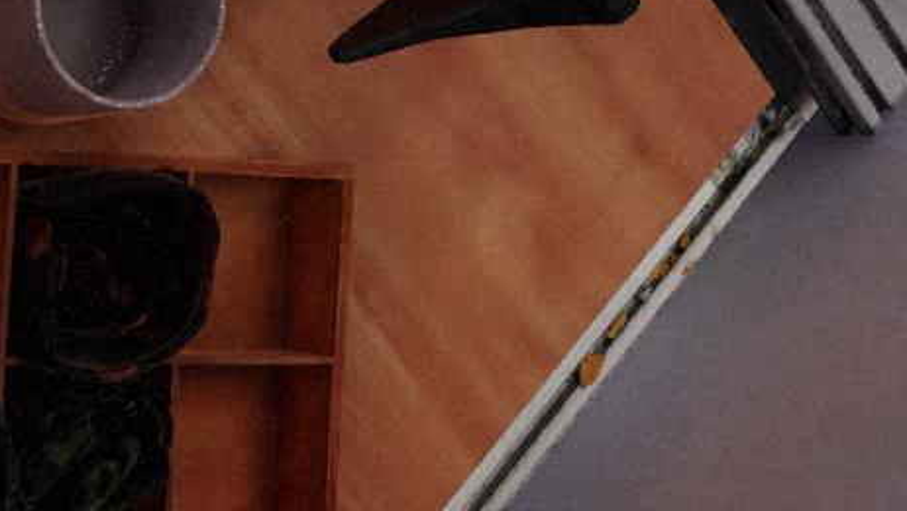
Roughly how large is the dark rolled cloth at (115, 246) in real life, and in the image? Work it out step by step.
Actual size ~ 8.8 cm
Edge pixels: (107, 382), (120, 169)
Size in pixels = sqrt((120 - 107)**2 + (382 - 169)**2) = 213 px
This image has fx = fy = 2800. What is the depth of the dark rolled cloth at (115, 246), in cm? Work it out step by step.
Distance = focal length * actual size / size in pixels = 2800 * 8.8 / 213 = 115.7 cm
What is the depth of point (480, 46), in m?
1.355
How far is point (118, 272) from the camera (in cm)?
119.1
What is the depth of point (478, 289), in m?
1.356
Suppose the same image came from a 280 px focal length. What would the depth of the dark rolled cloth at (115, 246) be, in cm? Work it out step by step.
Distance = focal length * actual size / size in pixels = 280 * 8.8 / 213 = 11.6 cm
